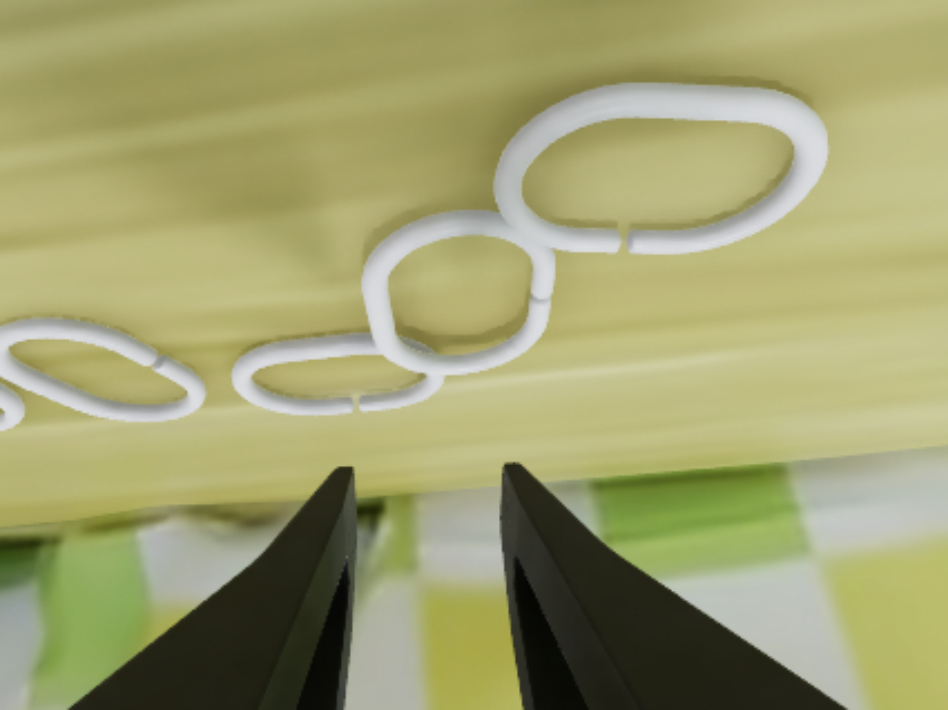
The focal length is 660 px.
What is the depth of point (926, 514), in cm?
23.2
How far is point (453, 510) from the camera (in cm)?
26.2
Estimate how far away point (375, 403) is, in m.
0.183
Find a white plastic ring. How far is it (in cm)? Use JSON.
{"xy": [487, 226], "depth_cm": 11.8}
